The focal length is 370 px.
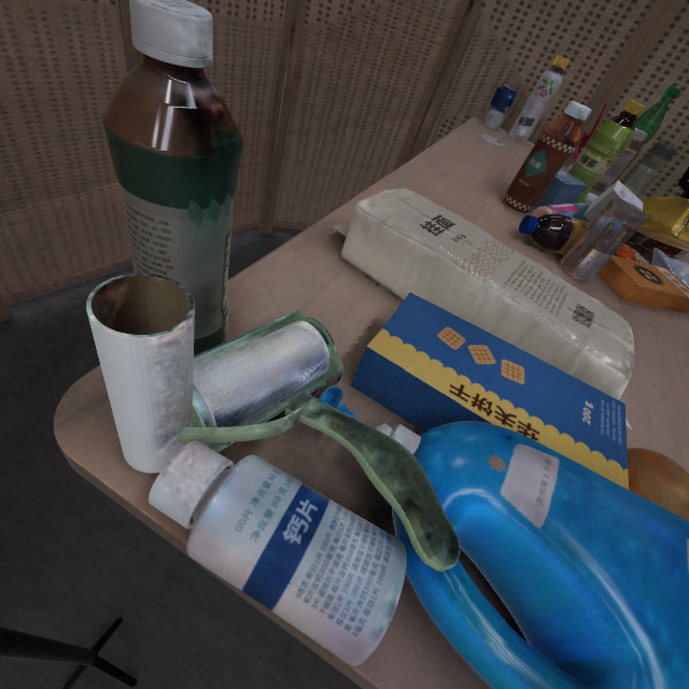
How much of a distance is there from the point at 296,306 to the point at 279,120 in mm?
1278

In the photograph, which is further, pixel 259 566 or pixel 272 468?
pixel 272 468

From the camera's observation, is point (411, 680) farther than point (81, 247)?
No

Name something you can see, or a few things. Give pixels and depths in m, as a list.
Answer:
- brown drink bottle (547, 144): 0.635 m
- cardboard tube (155, 412): 0.184 m

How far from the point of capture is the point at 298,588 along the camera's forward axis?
0.555 ft

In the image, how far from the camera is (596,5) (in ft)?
3.386

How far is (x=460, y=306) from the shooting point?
0.380 meters

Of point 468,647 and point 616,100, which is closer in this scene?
point 468,647

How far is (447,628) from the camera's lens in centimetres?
18.1

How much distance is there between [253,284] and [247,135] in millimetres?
1177

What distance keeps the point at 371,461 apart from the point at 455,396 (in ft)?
0.322

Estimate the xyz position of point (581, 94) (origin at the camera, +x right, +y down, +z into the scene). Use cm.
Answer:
(73.8, -77.8, 115.6)

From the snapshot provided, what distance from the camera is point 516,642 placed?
0.570ft

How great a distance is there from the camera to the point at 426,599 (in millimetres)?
189

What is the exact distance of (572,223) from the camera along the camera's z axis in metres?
0.591

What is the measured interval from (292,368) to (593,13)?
4.700 feet

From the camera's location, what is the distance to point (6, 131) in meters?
0.814

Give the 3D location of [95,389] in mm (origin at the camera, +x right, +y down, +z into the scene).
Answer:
(-171, 31, 255)
